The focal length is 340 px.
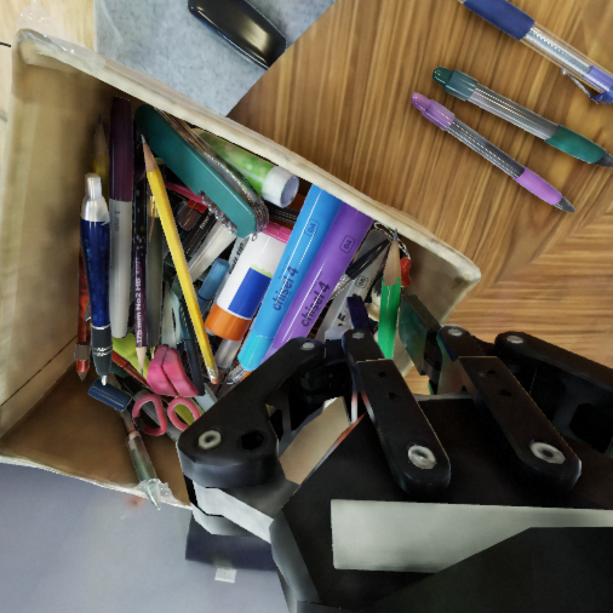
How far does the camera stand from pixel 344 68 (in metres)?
0.207

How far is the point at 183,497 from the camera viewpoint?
235mm

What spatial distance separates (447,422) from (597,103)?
0.247 metres

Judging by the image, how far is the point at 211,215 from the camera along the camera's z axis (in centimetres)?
21.0

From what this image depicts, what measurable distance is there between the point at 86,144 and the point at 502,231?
0.268 meters

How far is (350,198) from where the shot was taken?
0.459 feet

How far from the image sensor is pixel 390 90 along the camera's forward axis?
0.695 feet

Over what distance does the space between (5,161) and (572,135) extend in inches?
11.80

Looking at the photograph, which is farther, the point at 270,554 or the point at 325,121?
the point at 270,554

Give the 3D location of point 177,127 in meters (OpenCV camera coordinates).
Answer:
(-0.068, -0.094, 0.181)

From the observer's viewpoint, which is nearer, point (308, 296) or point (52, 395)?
point (308, 296)

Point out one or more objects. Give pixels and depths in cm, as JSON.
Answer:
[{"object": "teal pocket knife", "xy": [246, 211], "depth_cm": 17.5}, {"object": "ballpoint", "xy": [92, 231], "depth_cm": 17.7}, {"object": "green pencil", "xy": [384, 333], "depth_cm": 16.2}, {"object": "clear blue pen", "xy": [596, 74], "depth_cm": 19.9}, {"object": "blue marker", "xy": [304, 239], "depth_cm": 17.8}]

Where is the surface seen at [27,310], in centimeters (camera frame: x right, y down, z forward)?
(-15.1, 0.3, 18.4)

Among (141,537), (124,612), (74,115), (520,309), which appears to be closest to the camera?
(74,115)

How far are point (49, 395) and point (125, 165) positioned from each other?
0.186 m

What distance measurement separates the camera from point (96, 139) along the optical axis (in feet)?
0.551

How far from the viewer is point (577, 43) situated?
0.660 ft

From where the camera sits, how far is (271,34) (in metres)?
0.561
